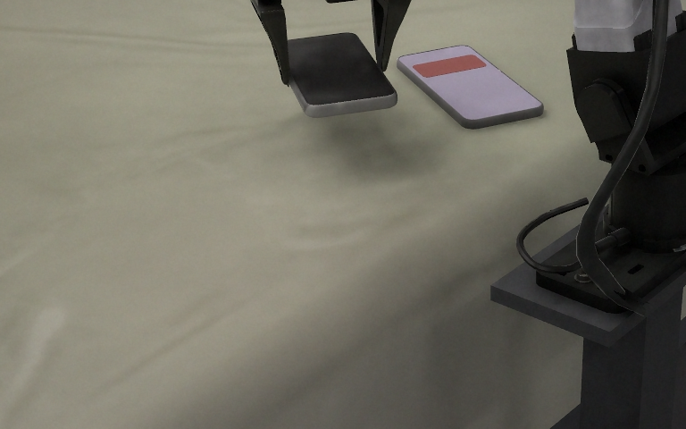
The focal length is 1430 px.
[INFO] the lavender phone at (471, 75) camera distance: 51.3 inches.
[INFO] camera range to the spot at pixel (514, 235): 43.5 inches.
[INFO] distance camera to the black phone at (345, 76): 46.1 inches.
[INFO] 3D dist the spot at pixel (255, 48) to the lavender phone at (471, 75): 9.0 inches.
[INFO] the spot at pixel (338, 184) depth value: 45.0 inches.
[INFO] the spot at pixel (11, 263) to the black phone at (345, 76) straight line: 12.2 inches.
